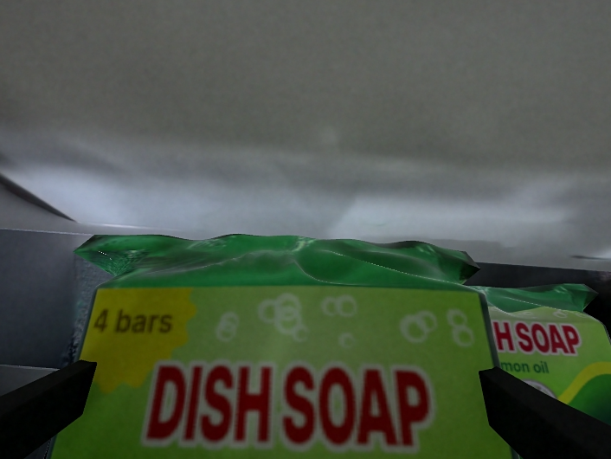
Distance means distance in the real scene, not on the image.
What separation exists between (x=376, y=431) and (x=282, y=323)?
0.029 meters

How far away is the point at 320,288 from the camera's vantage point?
7.0 cm

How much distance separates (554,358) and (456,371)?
135mm

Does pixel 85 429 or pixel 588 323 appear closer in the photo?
pixel 85 429

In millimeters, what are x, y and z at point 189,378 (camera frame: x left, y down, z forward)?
(26, 33, 66)

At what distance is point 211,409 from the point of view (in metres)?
0.064

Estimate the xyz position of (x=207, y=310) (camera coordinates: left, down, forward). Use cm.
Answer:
(2.3, 1.9, 7.0)

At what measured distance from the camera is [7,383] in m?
0.188

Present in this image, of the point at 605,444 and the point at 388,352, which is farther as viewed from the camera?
the point at 388,352

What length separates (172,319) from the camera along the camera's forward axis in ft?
0.231

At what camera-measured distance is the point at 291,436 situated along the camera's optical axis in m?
0.061

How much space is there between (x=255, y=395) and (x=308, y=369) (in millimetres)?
12

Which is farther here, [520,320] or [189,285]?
[520,320]

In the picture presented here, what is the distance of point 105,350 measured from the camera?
7.0cm

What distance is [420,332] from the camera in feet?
0.216

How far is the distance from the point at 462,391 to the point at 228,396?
0.049m

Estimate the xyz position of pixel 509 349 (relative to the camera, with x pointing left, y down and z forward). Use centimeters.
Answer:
(-10.6, 6.3, 15.4)

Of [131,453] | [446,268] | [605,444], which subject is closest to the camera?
[605,444]

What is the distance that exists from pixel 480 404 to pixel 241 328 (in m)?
0.053

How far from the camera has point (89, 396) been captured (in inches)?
2.61

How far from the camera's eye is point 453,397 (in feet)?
0.203

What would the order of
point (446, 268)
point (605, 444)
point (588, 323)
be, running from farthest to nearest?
point (588, 323) → point (446, 268) → point (605, 444)
